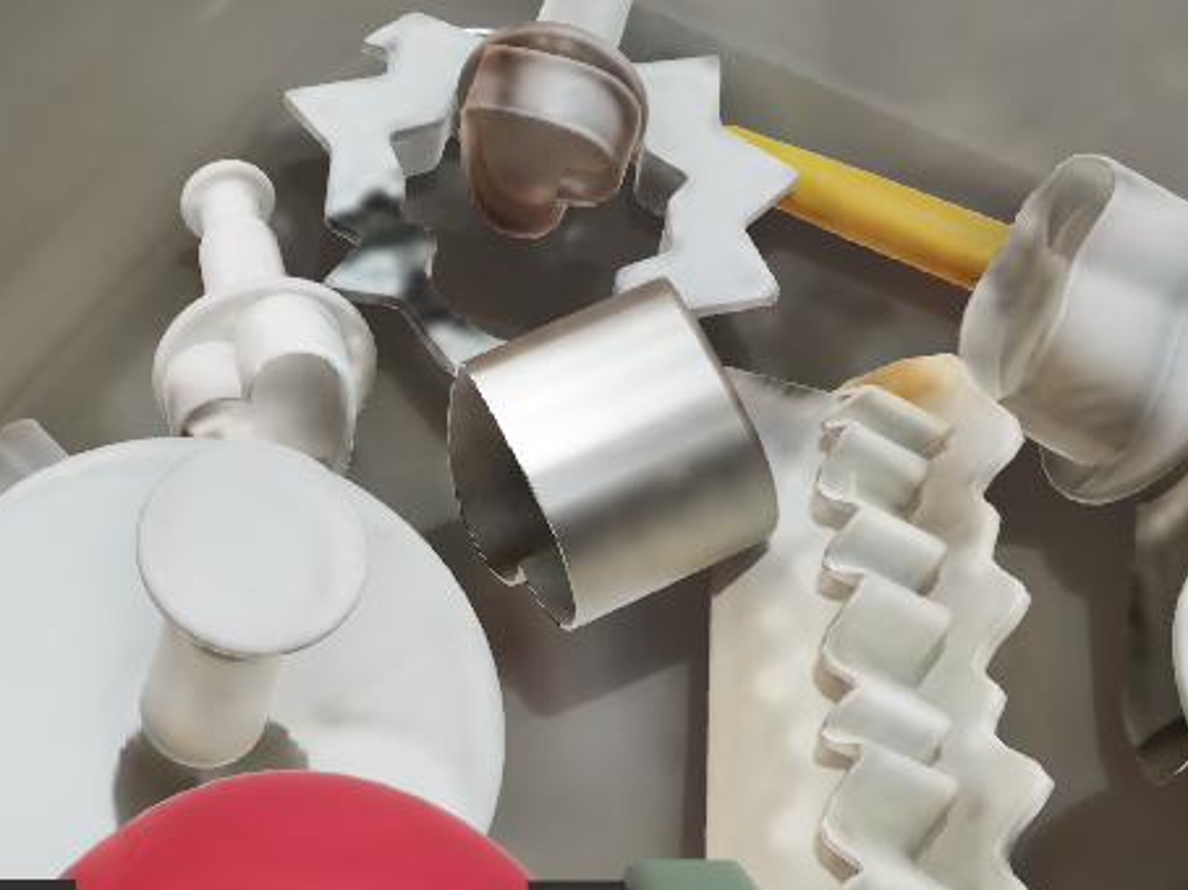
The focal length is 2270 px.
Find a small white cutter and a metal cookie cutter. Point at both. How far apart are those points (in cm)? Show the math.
Small white cutter: pixel (299, 365), depth ≈ 21.5 cm
Metal cookie cutter: pixel (569, 446), depth ≈ 20.0 cm
Gap across the image ≈ 2.5 cm
Depth gap = 21.5 - 20.0 = 1.5 cm
Total distance = √(gap across the image² + depth gap²) = √(2.5² + 1.5²) = 2.9 cm
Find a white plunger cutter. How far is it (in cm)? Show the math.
Location: (1126, 302)
Opposite edges: (1041, 454), (1187, 201)
Span in pixels = √((1187 - 1041)² + (454 - 201)²) = 292 px
Real span ≈ 2.7 cm
Depth = focal length × real span / span in pixels = 2270 × 2.7 / 292 = 21.0 cm
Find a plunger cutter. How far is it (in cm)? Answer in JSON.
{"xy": [576, 137], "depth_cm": 22.7}
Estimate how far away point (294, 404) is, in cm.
21.8
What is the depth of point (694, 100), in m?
0.247
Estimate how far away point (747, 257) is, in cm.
23.4
